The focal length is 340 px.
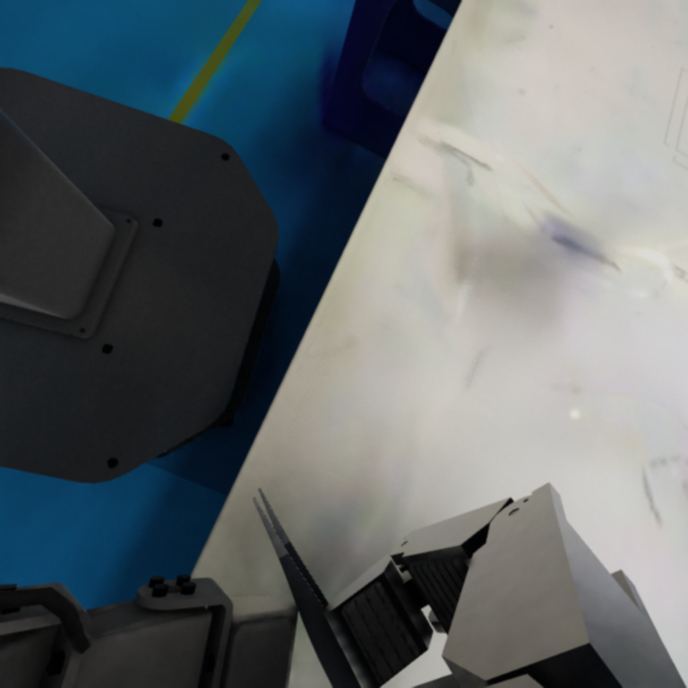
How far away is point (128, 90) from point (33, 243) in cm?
88.6

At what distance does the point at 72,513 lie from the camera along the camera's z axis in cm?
74.1

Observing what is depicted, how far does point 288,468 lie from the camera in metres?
0.16

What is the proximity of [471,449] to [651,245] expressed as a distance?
0.18 m

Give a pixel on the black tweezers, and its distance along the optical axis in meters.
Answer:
(313, 614), 0.109 meters

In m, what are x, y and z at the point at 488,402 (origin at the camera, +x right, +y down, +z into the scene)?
(0.077, 0.031, 0.179)

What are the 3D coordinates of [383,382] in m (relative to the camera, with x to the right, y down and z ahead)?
(0.020, 0.019, 0.170)

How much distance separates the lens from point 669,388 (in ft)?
0.66

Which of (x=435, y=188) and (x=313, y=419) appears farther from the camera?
(x=435, y=188)

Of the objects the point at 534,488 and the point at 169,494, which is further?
the point at 169,494

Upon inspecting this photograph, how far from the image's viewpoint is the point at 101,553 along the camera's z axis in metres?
0.74

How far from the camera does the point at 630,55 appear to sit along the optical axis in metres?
0.24

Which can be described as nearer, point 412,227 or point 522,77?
point 412,227

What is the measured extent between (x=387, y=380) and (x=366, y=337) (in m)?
0.02

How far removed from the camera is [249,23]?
1.03m

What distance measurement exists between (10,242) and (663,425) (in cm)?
52.1

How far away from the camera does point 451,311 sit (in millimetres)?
184

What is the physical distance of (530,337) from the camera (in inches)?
7.47
